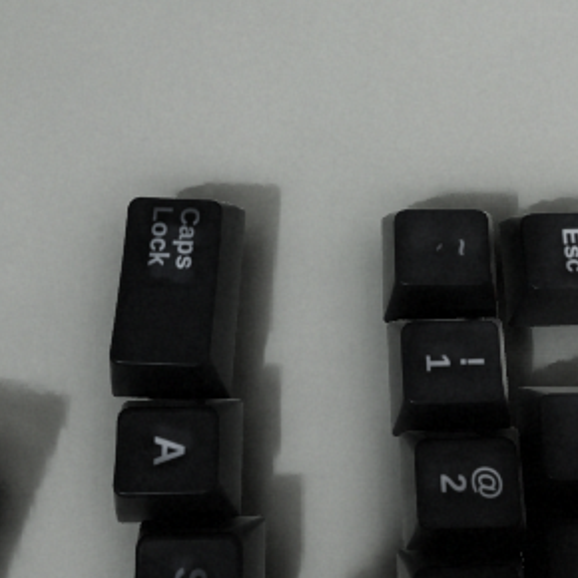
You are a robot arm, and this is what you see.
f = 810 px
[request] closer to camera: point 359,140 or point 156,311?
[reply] It looks like point 156,311 is nearer.
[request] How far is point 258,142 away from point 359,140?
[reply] It comes to 18 mm.
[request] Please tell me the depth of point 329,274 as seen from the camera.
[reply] It's 137 mm away.
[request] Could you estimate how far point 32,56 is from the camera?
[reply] Point 32,56 sits about 155 mm away.
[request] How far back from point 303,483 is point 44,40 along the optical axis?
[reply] Roughly 31 mm farther from the camera.
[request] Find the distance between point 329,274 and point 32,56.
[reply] Best guess: 68 mm.
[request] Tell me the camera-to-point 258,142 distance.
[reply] It's 146 mm away.
